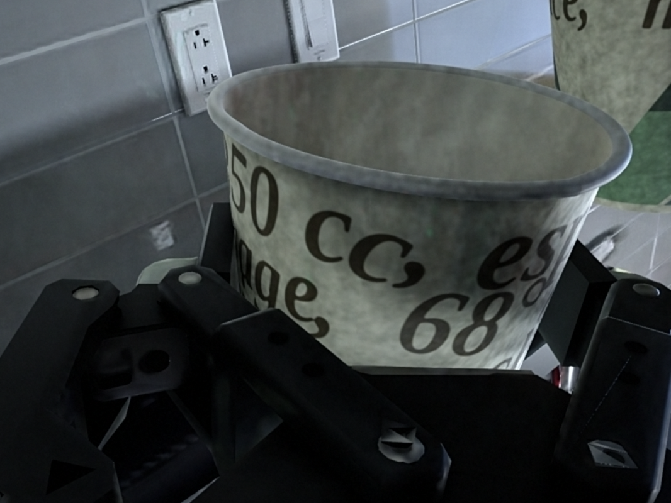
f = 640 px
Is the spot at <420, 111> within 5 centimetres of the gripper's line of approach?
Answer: yes
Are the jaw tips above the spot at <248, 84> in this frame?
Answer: No.
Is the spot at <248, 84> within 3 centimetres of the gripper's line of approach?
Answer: no
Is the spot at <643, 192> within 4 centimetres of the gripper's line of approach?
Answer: no
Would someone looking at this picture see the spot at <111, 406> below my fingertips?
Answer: Yes.
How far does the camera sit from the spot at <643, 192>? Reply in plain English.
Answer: The scene depth at the spot at <643, 192> is 20.5 centimetres.
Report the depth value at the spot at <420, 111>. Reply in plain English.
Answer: Seen from the camera, the spot at <420, 111> lies at a depth of 17.6 centimetres.
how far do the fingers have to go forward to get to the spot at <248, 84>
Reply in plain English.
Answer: The fingertips would draw level with the spot at <248, 84> after a forward move of 0.5 centimetres.
